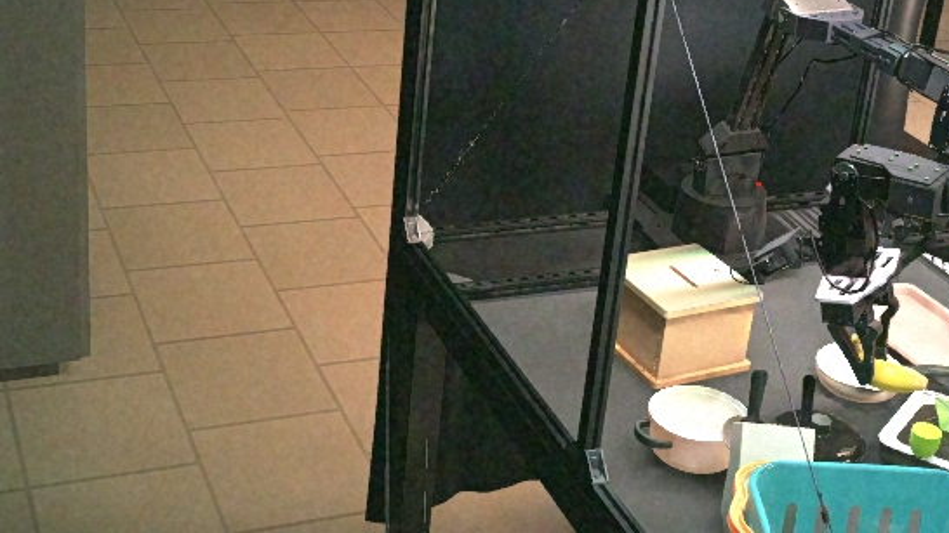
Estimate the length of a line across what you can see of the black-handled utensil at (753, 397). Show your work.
Physical size ~ 5.5 cm
Endpoints: (752, 423), (756, 370)
Apparent size = sqrt((756 - 752)**2 + (423 - 370)**2) = 53 px
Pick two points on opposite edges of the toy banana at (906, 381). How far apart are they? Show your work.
Physical size ~ 5.8 cm
Endpoints: (874, 373), (926, 387)
Apparent size = sqrt((926 - 874)**2 + (387 - 373)**2) = 54 px
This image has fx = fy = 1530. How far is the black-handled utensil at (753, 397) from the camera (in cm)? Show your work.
Depth = focal length * physical size / apparent size = 1530 * 5.5 / 53 = 158.8 cm
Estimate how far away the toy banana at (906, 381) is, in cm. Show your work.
Depth = focal length * physical size / apparent size = 1530 * 5.8 / 54 = 164.3 cm
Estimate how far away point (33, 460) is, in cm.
287.2
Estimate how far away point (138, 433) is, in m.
2.991
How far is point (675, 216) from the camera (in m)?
2.208
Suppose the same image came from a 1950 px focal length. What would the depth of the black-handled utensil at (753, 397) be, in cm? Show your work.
Depth = focal length * physical size / apparent size = 1950 * 5.5 / 53 = 202.4 cm
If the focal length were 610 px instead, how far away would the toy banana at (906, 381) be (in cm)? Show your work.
Depth = focal length * physical size / apparent size = 610 * 5.8 / 54 = 65.5 cm
